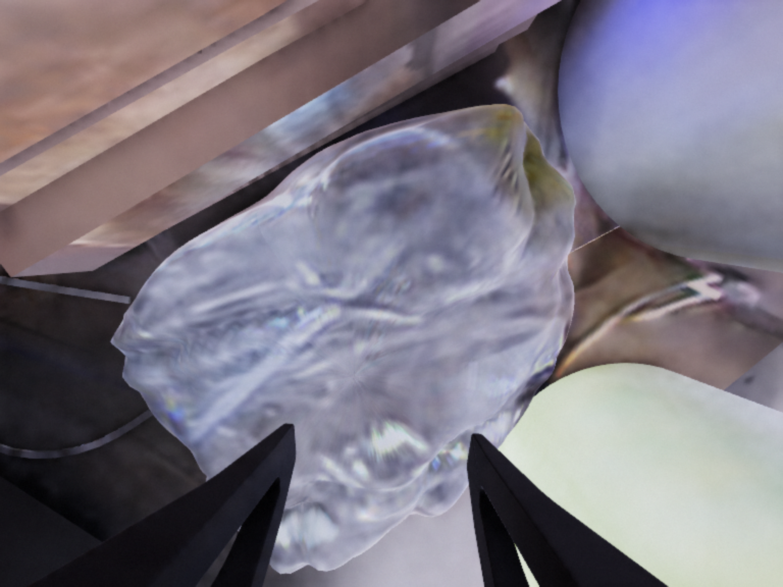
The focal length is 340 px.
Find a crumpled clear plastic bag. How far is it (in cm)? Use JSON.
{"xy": [369, 344], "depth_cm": 19.9}
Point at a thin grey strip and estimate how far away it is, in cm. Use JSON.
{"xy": [90, 292], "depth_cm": 27.3}
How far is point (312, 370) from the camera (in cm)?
20.5
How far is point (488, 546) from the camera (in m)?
0.085
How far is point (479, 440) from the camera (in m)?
0.097
